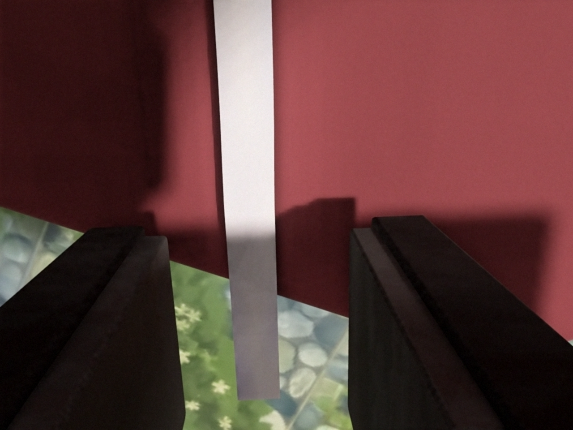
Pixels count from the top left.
Q1. i need the depth for the point at column 296, row 169
A1. 79mm

Q2. Using depth, how far is the point at column 6, row 171 from the long white strip near column 253, row 158?
A2. 39mm

Q3. For this image, determine the depth of the long white strip near column 253, row 158.
A3. 71mm

Q4. How far away from the viewer does the point at column 160, row 210 sit?
A4. 80mm

Q5. Please give distance of the point at column 503, row 66 from the point at column 296, row 169.
A5. 35mm

Q6. Depth to the point at column 191, row 166, please.
A6. 78mm

Q7. What is the Euclidean distance between the point at column 191, row 166 and the point at column 453, row 65?
A7. 43mm

Q8. I want to know how far the point at column 301, row 297 is from the point at column 160, row 210.
A8. 28mm

